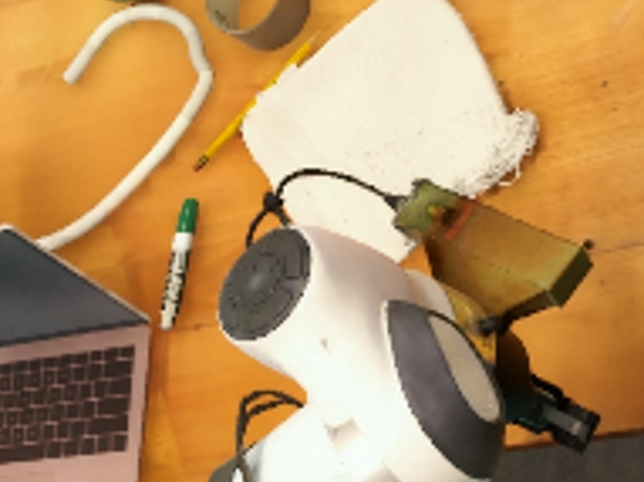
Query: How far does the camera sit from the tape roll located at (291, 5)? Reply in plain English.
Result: Around 1.58 m.
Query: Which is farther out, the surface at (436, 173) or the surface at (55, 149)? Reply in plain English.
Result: My answer is the surface at (55, 149).
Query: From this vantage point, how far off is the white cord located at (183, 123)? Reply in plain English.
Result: 1.64 m or so.
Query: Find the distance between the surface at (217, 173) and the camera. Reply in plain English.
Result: Close to 1.61 m.
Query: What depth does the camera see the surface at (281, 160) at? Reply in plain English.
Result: About 1.57 m.
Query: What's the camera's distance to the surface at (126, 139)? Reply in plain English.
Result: That's 1.69 m.
